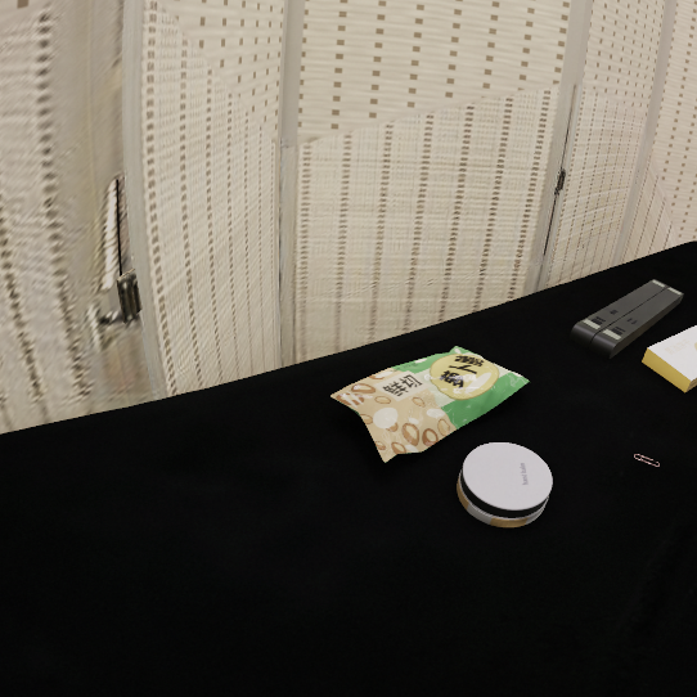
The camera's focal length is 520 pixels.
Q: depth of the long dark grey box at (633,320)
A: 0.614 m
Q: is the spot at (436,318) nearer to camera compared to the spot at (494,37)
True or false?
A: False
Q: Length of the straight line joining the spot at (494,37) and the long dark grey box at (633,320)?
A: 0.515 m
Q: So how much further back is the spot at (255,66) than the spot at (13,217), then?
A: 0.233 m
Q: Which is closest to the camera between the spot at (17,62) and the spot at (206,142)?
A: The spot at (17,62)
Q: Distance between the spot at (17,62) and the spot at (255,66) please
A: 0.377 m
